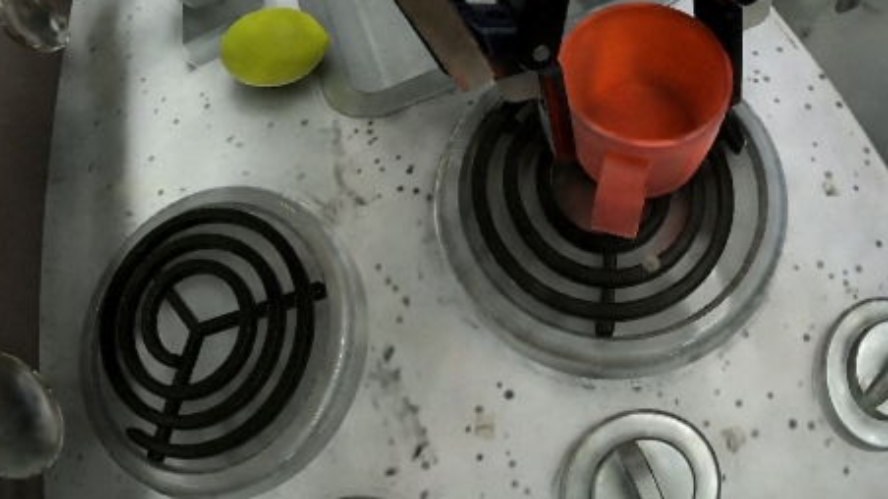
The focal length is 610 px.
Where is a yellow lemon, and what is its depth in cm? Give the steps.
Pixel: (299, 48)
Edges: (220, 47), (326, 47)
Apparent span = 326 - 220 = 106 px
Real span ≈ 5.0 cm
Distance from the camera = focal length · real span / apparent span = 610 · 5.0 / 106 = 28.8 cm
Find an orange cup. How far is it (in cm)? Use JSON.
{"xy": [643, 136], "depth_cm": 19.6}
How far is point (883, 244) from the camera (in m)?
0.165
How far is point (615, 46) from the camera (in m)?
0.191
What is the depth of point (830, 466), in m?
0.143
